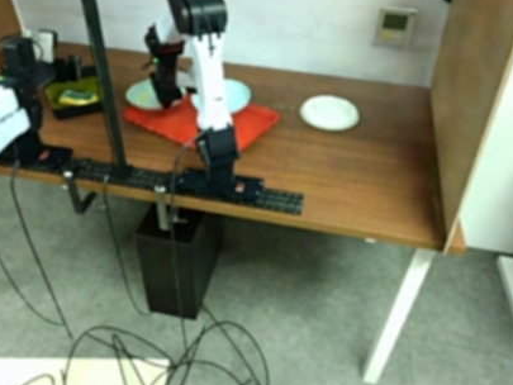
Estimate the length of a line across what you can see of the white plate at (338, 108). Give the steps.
Physical span ≈ 17.6 cm
Opposite edges: (300, 112), (356, 112)
Span in the image = 356 - 300 = 56 px
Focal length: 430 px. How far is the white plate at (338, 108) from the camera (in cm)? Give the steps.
Distance = focal length * physical span / span in the image = 430 * 17.6 / 56 = 135.1 cm
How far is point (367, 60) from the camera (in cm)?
154.4
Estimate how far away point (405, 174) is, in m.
1.147
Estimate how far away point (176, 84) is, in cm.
119.9
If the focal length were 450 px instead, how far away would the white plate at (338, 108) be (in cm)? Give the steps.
Distance = focal length * physical span / span in the image = 450 * 17.6 / 56 = 141.4 cm
